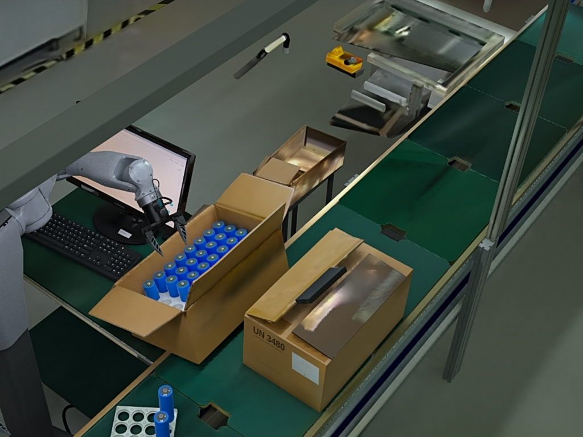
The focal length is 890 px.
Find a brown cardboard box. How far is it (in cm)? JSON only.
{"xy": [335, 307], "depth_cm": 261.4}
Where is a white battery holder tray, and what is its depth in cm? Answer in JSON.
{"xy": [128, 408], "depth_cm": 258.5}
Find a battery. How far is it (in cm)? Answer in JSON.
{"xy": [161, 427], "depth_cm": 242.0}
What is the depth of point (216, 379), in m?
2.697
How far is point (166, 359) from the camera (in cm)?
274.2
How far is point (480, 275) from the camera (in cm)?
325.3
